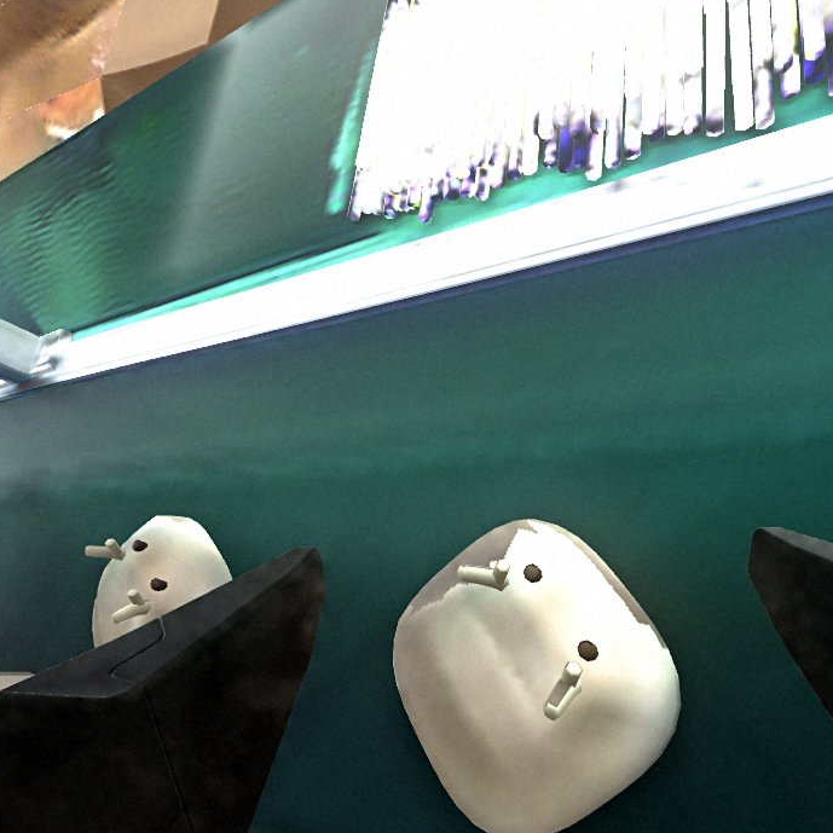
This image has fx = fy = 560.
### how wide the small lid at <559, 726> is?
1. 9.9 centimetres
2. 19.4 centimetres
1

